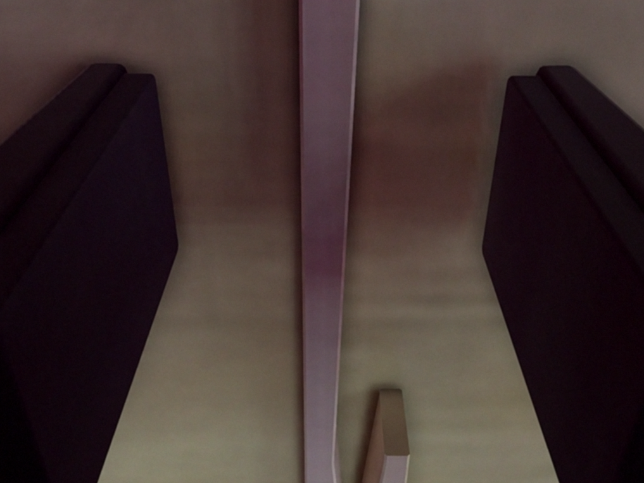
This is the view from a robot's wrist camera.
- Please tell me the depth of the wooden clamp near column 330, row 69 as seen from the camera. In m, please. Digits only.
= 0.067
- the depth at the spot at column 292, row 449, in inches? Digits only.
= 4.6
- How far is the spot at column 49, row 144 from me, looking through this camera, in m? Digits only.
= 0.054
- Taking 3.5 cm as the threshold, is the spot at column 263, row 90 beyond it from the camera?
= yes
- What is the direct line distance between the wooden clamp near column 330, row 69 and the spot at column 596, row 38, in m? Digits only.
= 0.034
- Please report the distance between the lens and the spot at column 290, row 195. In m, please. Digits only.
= 0.090
